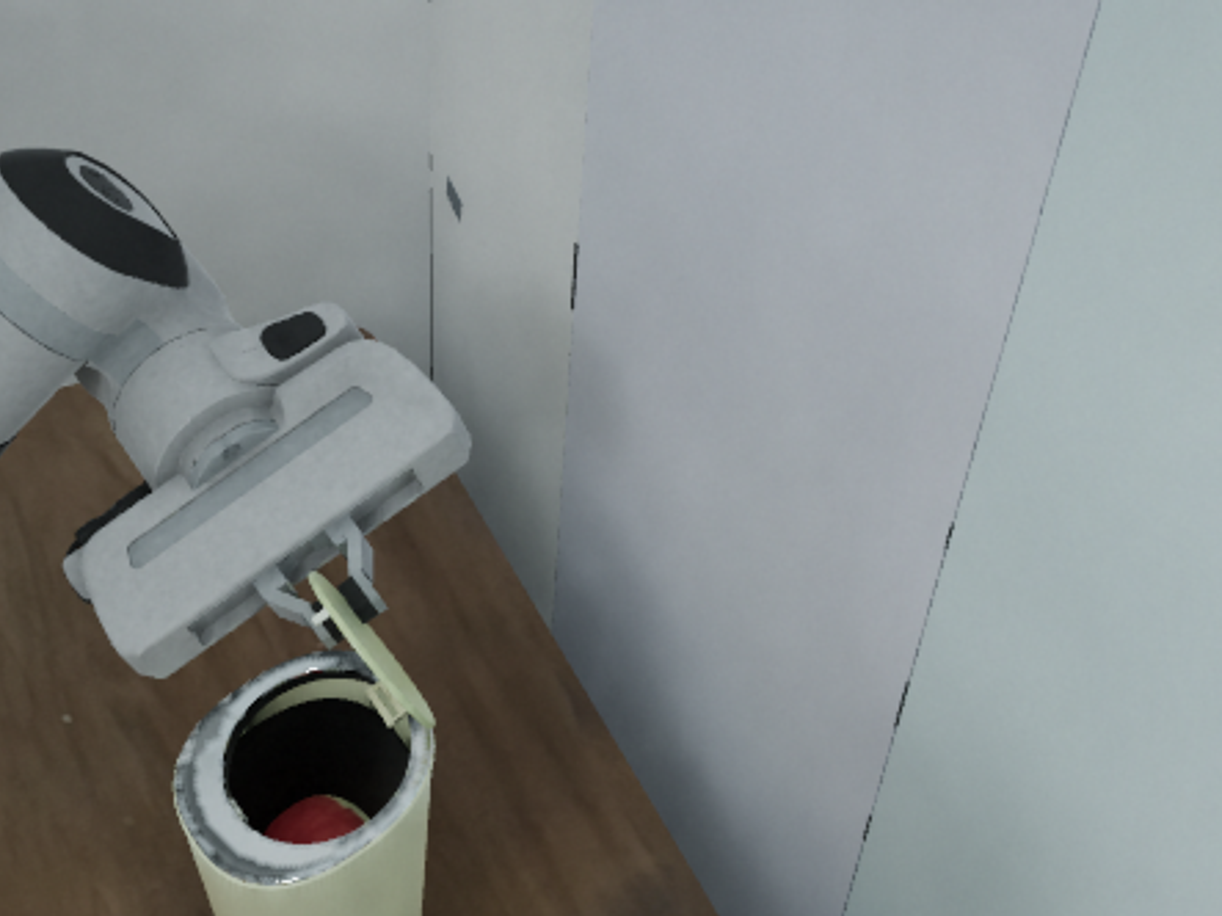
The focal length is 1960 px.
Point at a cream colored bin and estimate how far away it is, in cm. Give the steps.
Location: (359, 715)
Edges: (174, 789), (427, 808)
Size in pixels = sqrt((427 - 174)^2 + (808 - 789)^2) = 254 px
Physical size: about 12.6 cm
Depth = focal length * physical size / size in pixels = 1960 * 12.6 / 254 = 97.2 cm
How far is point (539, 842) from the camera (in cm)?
112.4
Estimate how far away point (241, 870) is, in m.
0.933
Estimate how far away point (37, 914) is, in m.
1.076
